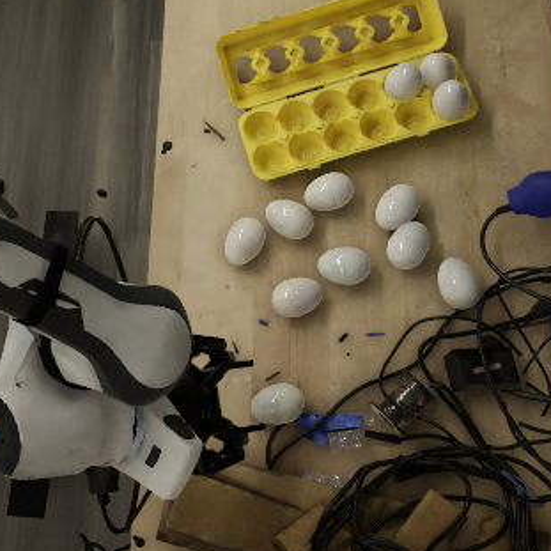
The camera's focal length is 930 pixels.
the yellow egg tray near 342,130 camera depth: 4.0 feet
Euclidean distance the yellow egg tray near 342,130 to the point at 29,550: 4.2 feet
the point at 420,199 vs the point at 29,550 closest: The point at 420,199
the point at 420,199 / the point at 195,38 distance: 1.3 feet
